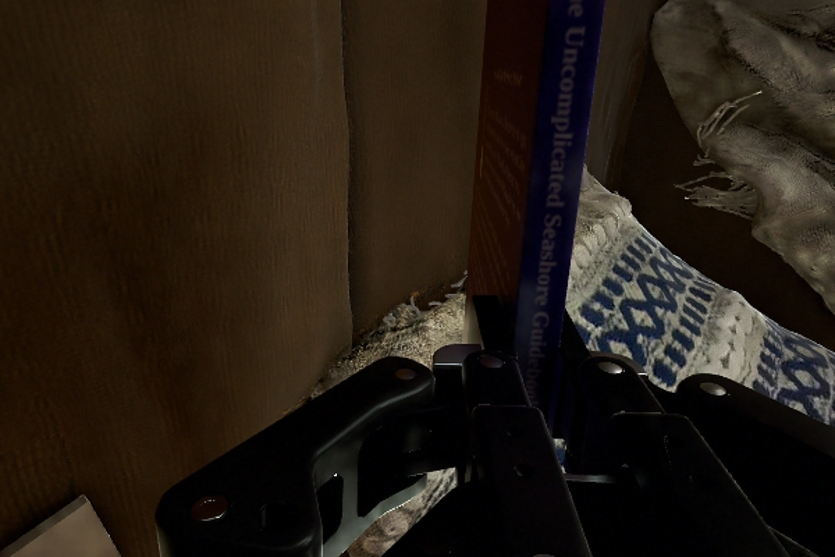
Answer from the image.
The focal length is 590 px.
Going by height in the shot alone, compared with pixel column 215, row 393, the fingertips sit higher.
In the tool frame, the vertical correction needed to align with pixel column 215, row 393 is 0.104 meters down.
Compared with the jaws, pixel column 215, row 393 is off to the left.
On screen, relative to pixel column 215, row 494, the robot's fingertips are higher.
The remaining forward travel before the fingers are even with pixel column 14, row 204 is 0.054 meters.
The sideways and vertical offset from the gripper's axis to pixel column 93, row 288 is 0.163 meters to the left and 0.020 meters down.
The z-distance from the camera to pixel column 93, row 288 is 0.251 meters.
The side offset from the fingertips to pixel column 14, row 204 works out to 0.176 meters to the left.
